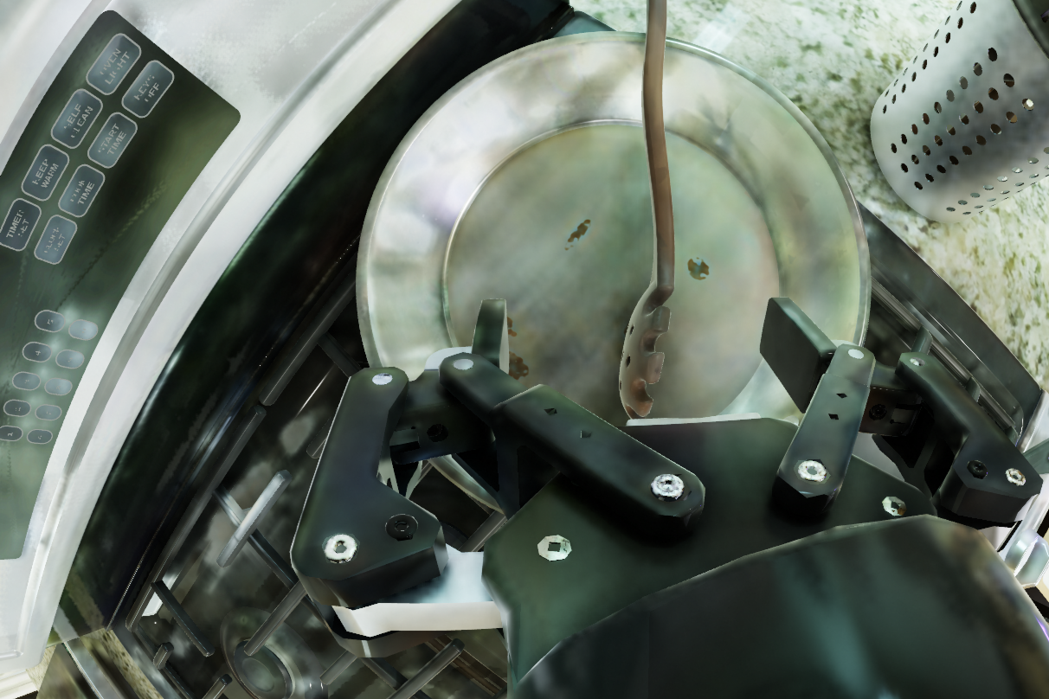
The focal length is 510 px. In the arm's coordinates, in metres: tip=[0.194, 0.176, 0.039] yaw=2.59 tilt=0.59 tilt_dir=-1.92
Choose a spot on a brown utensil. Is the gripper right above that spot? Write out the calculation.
Brown utensil: at (637, 342)
Going straight down, the gripper lands at: (626, 332)
Error right in the image: about 0.003 m
Error up in the image: about -0.007 m
Image right, in the arm's axes = (cos(yaw), sin(yaw)) = (cos(2.59), sin(2.59)) = (-0.852, 0.524)
Image up, in the arm's axes = (-sin(yaw), cos(yaw)) = (-0.524, -0.852)
Move = error right * image right + error up * image up = 0.003 * (-0.852, 0.524) + (-0.007) * (-0.524, -0.852) = (0.001, 0.008) m
Target = tip + move = (0.194, 0.176) + (0.001, 0.008) = (0.195, 0.184) m
Length of the move = sqrt(0.001^2 + 0.008^2) = 0.008 m
Lined up (within 0.02 m)? 0.008 < 0.02, so yes
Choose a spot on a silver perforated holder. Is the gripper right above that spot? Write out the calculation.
Silver perforated holder: at (976, 185)
Going straight down, the gripper lands at: (626, 332)
Error right in the image: about 0.227 m
Error up in the image: about 0.077 m
Image right, in the arm's axes = (cos(yaw), sin(yaw)) = (cos(2.59), sin(2.59)) = (-0.852, 0.524)
Image up, in the arm's axes = (-sin(yaw), cos(yaw)) = (-0.524, -0.852)
Move = error right * image right + error up * image up = 0.227 * (-0.852, 0.524) + 0.077 * (-0.524, -0.852) = (-0.234, 0.053) m
Target = tip + move = (0.194, 0.176) + (-0.234, 0.053) = (-0.040, 0.229) m
Length of the move = sqrt((-0.234)^2 + 0.053^2) = 0.240 m
Lined up (within 0.02 m)? 0.240 >= 0.02, so no
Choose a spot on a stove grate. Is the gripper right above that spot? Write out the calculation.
Stove grate: at (272, 557)
Going straight down, the gripper lands at: (626, 332)
Error right in the image: about -0.251 m
Error up in the image: about -0.164 m
Image right, in the arm's axes = (cos(yaw), sin(yaw)) = (cos(2.59), sin(2.59)) = (-0.852, 0.524)
Image up, in the arm's axes = (-sin(yaw), cos(yaw)) = (-0.524, -0.852)
Move = error right * image right + error up * image up = -0.251 * (-0.852, 0.524) + (-0.164) * (-0.524, -0.852) = (0.300, 0.008) m
Target = tip + move = (0.194, 0.176) + (0.300, 0.008) = (0.494, 0.184) m
Length of the move = sqrt(0.300^2 + 0.008^2) = 0.300 m
Lined up (within 0.02 m)? 0.300 >= 0.02, so no
